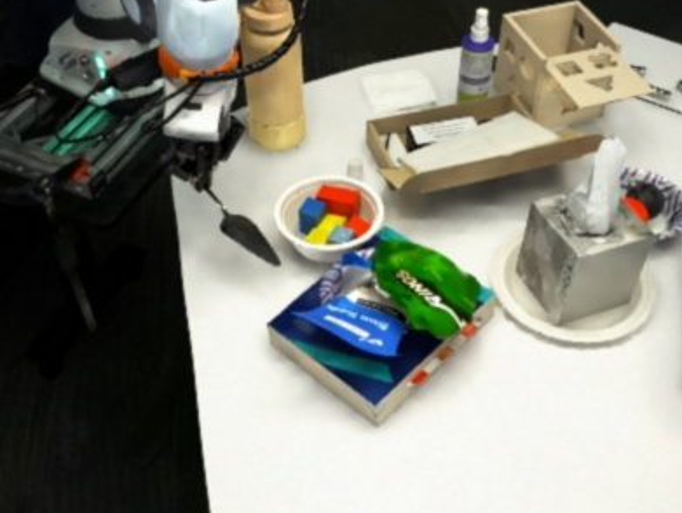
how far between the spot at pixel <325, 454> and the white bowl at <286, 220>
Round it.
Close to 0.4 m.
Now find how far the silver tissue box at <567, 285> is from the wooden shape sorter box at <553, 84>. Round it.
My estimate is 0.6 m.
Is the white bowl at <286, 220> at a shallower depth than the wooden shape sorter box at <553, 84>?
yes
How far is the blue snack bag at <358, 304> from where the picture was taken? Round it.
1.0 m.
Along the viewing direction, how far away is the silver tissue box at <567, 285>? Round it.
Roughly 1.1 m.
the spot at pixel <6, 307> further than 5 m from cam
no
